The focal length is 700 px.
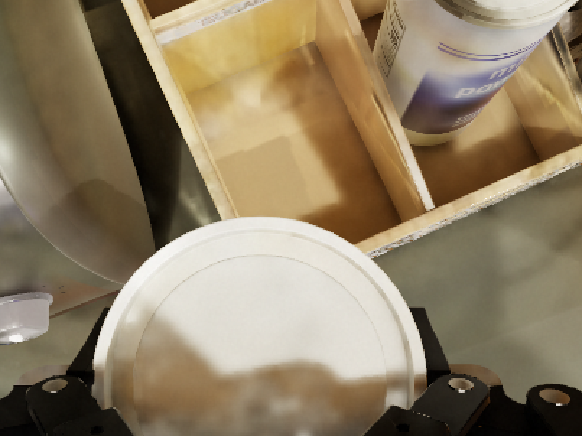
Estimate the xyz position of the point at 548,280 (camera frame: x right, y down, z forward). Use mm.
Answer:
(162, 40, 436)

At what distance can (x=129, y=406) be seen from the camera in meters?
0.16

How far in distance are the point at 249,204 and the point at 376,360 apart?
0.929 ft

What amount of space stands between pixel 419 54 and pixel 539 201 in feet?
0.57

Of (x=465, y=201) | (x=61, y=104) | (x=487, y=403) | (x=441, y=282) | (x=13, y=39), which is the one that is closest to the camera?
(x=487, y=403)

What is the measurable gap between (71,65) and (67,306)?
14.4 centimetres

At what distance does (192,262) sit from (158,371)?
0.03 meters

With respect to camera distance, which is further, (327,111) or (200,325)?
(327,111)

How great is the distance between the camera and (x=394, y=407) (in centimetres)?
13.1

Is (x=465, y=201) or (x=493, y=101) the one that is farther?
(x=493, y=101)

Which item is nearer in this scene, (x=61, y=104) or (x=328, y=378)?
(x=328, y=378)

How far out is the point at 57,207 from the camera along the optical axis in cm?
26.5

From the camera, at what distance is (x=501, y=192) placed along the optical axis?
14.15 inches

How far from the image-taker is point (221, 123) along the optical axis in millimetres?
446

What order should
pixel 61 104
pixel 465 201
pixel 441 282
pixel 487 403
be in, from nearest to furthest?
pixel 487 403, pixel 61 104, pixel 465 201, pixel 441 282

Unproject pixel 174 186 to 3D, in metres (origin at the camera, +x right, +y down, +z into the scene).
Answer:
(-0.075, -0.020, 0.449)

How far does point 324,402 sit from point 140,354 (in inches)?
1.73

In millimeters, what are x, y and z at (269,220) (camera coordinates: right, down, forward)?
(-5, 1, 162)

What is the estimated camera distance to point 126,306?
16.1 centimetres

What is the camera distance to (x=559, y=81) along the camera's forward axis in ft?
1.23

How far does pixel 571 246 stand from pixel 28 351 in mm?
347

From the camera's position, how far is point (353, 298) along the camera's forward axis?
163 millimetres

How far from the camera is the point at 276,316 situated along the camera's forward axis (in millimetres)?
162
